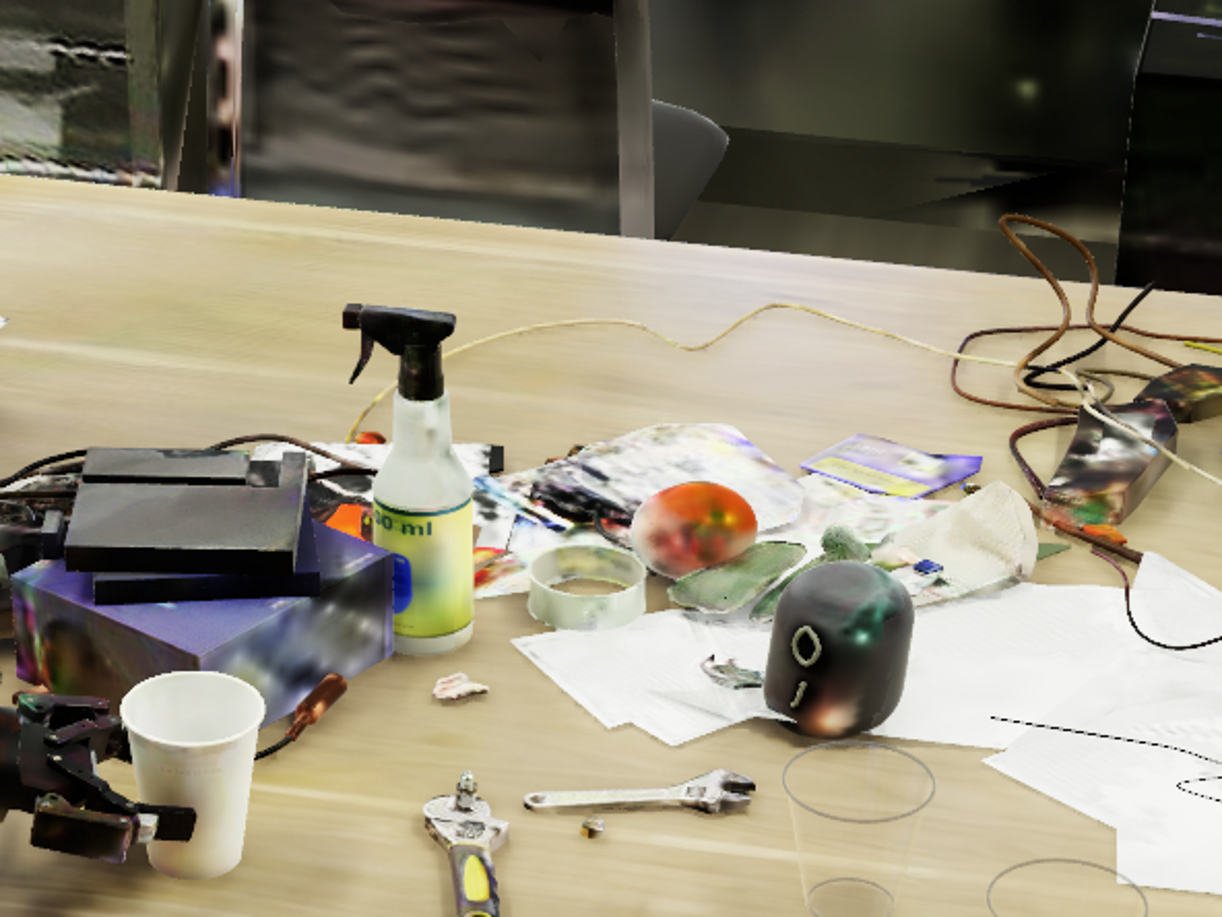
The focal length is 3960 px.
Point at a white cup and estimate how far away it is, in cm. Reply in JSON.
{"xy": [219, 715], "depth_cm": 250.7}
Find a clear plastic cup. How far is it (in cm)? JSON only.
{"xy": [872, 810], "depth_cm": 248.7}
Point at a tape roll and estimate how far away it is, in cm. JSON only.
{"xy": [566, 612], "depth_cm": 276.6}
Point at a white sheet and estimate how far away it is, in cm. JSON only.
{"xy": [1026, 651], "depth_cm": 275.6}
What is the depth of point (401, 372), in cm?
265.7
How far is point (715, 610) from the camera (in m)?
2.773
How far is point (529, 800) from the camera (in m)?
2.576
